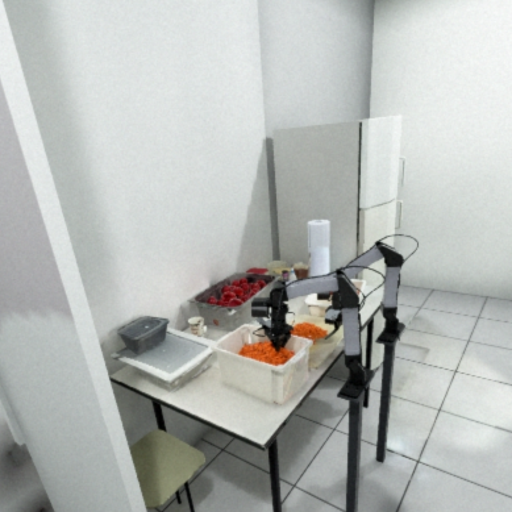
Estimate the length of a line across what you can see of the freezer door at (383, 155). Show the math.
Actual size ≈ 47.9 cm
Edge pixels: (382, 203), (384, 117)
Apparent size = √((384 - 382)² + (203 - 117)²) = 86 px
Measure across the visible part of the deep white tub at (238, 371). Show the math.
Actual size ≈ 37.4 cm
Edge pixels: (217, 353), (307, 375)
Apparent size = √((307 - 217)² + (375 - 353)²) = 93 px
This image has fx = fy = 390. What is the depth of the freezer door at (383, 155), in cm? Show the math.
Depth = focal length · actual size / apparent size = 390 · 47.9 / 86 = 217.2 cm
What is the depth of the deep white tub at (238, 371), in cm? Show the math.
Depth = focal length · actual size / apparent size = 390 · 37.4 / 93 = 156.8 cm
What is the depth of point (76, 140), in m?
1.488
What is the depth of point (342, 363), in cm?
283.9
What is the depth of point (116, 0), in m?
1.520
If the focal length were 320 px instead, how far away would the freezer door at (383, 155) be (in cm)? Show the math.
Depth = focal length · actual size / apparent size = 320 · 47.9 / 86 = 178.2 cm
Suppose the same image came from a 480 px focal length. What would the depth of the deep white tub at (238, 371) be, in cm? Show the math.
Depth = focal length · actual size / apparent size = 480 · 37.4 / 93 = 193.0 cm
